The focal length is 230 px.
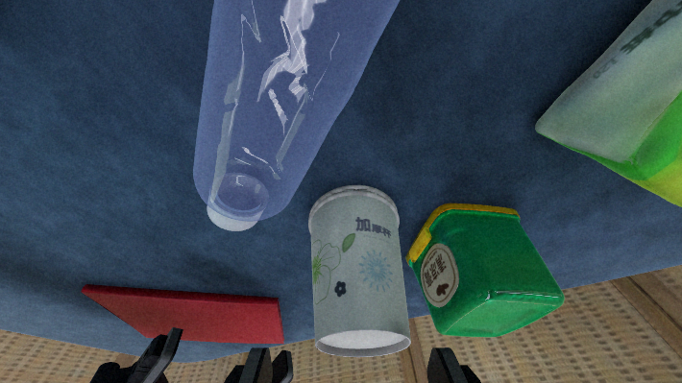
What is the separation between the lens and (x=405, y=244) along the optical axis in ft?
0.727

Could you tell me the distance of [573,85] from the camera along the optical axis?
0.118 meters

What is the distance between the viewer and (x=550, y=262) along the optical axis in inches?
9.86

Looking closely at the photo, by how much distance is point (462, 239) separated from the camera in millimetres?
162

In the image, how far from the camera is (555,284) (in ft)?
0.480

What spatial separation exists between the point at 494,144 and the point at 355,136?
0.089 metres

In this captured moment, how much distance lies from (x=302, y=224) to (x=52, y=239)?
23.6 cm

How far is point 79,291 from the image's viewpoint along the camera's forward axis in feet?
0.919

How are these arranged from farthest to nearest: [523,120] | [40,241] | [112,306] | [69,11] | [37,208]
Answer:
[112,306] → [40,241] → [37,208] → [523,120] → [69,11]

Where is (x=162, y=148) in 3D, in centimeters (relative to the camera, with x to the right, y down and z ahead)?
(-11.4, -2.8, 14.2)

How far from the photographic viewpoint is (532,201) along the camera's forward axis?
184 millimetres

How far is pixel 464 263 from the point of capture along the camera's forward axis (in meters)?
0.154

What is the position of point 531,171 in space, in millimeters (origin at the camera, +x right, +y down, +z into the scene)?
(134, -14, 163)

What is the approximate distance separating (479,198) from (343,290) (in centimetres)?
13.1

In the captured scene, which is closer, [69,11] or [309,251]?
[69,11]

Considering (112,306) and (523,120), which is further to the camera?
(112,306)

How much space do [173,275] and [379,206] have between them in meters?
0.252
